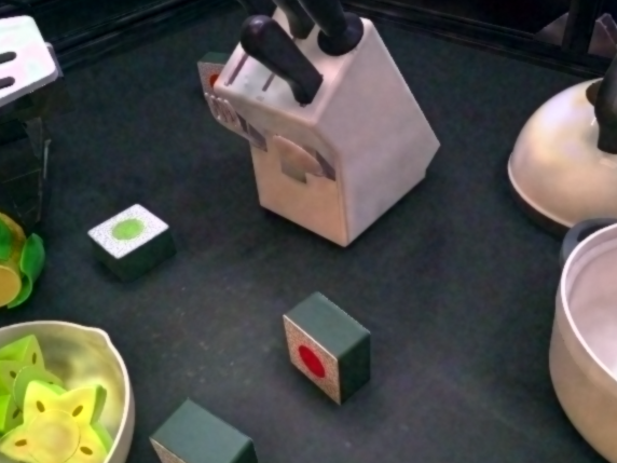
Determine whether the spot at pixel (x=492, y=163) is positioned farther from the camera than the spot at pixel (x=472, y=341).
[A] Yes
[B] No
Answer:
A
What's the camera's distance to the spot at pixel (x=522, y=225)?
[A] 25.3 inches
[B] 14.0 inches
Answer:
B
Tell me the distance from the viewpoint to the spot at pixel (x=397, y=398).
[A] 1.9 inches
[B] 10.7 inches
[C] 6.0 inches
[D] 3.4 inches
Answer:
B
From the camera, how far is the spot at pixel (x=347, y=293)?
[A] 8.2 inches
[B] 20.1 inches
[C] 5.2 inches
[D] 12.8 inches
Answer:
D
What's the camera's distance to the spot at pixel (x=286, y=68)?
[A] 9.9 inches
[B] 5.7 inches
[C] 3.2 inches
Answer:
A
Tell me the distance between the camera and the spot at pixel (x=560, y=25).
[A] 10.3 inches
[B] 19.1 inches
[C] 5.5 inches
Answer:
B
